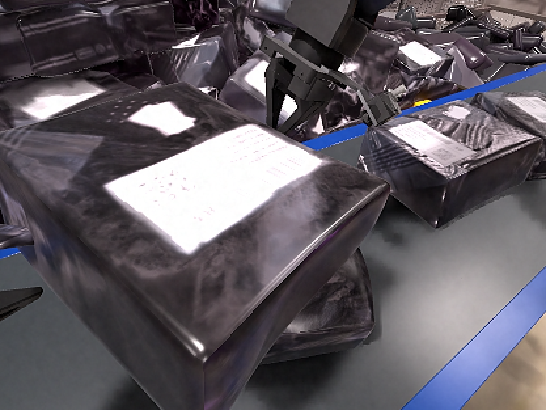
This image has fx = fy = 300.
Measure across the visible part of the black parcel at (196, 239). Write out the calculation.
Real size: about 29.7 cm
Edges: (42, 120), (295, 316)
Size in pixels = sqrt((295 - 42)^2 + (316 - 120)^2) = 320 px
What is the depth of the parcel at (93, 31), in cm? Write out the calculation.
Real size: about 31.9 cm
Edges: (24, 45), (174, 16)
Size in pixels = sqrt((174 - 24)^2 + (45 - 16)^2) = 153 px
Depth = focal length * real size / size in pixels = 300 * 31.9 / 153 = 62.5 cm
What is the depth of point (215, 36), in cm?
77.2
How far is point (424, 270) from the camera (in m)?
0.526
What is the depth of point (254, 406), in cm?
36.4
